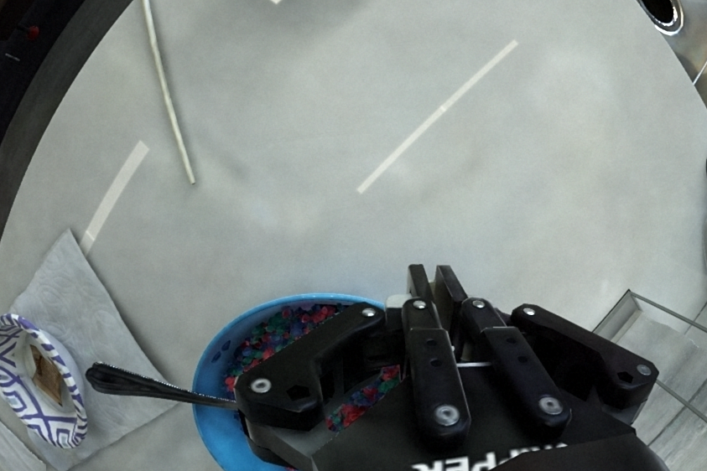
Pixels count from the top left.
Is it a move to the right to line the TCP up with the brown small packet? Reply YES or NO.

NO

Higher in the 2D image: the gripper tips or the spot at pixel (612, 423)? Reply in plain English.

The gripper tips are higher in the 2D image.

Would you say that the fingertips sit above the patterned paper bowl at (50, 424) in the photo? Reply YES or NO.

YES.

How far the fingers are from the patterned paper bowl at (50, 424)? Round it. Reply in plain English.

Distance is 41 centimeters.

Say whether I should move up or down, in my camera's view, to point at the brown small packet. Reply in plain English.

Looks like down.

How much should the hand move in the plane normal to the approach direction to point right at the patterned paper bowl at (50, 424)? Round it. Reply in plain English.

The gripper should go 37 centimeters to the left and 18 centimeters down.

